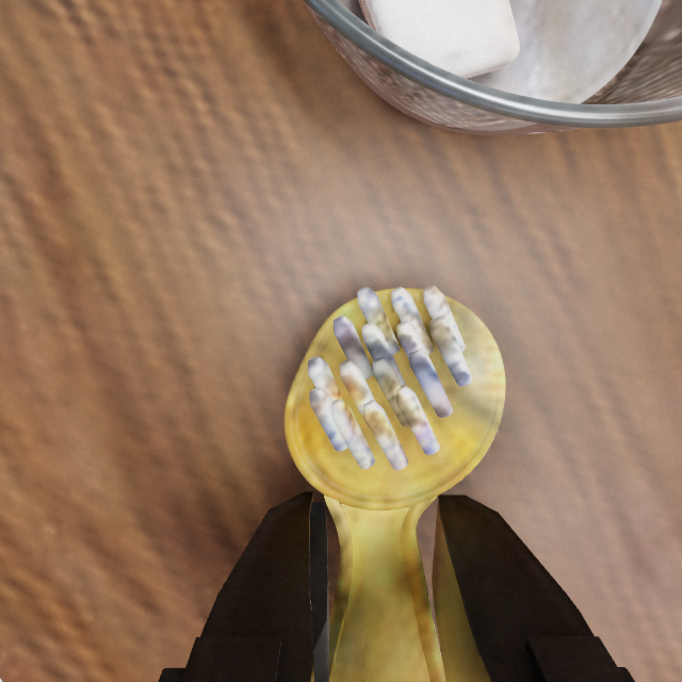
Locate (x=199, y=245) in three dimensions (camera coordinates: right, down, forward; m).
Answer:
(-0.035, -0.024, 0.125)

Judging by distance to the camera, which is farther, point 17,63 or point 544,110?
point 17,63

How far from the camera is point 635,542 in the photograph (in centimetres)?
13.2

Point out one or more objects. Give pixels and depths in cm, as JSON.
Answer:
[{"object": "yellow brush", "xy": [375, 410], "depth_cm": 9.4}]

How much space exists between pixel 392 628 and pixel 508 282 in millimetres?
82

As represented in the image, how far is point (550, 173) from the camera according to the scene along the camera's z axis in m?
0.122

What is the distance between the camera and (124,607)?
136 mm

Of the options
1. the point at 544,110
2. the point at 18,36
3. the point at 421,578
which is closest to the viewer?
the point at 544,110

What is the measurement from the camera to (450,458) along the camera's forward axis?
0.099m

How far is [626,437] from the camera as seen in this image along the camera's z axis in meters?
0.129

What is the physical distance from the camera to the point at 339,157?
12.2 cm

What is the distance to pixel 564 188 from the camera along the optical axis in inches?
4.82

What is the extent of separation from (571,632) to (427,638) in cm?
3.9

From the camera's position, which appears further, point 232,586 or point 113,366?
point 113,366

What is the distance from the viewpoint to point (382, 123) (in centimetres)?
12.1

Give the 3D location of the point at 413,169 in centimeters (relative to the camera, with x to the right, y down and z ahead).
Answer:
(1.8, -4.2, 12.2)

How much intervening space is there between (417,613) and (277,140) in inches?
4.32
